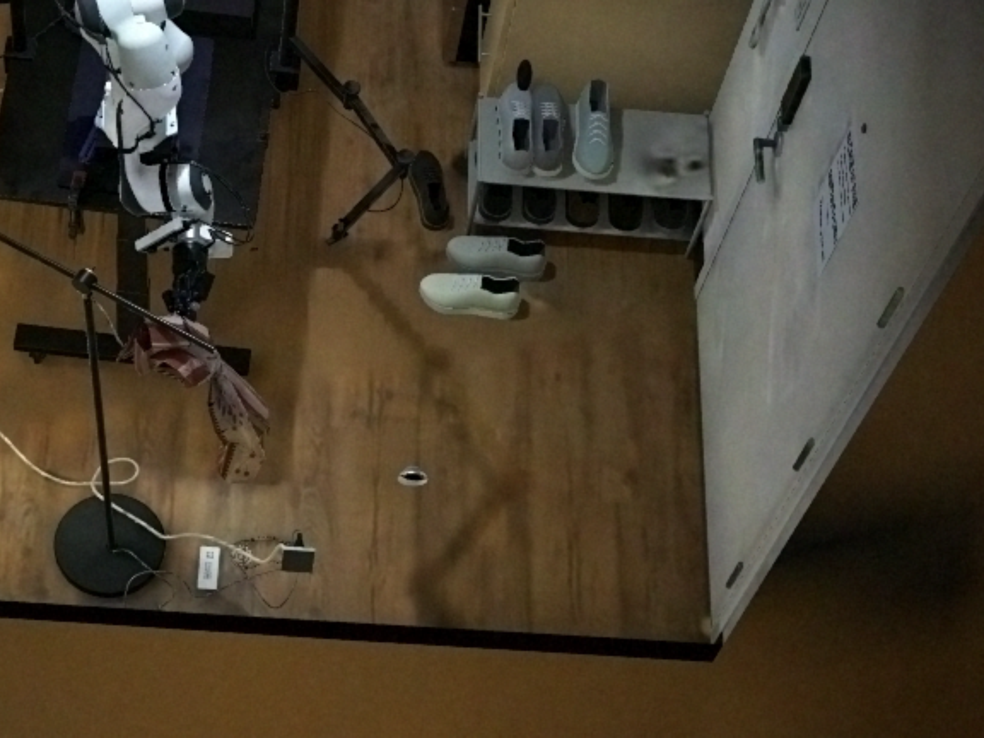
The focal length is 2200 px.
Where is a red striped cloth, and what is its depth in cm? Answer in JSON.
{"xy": [238, 429], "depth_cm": 458.3}
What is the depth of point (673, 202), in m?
5.921
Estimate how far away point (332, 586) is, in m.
5.442
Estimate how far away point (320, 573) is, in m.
5.457
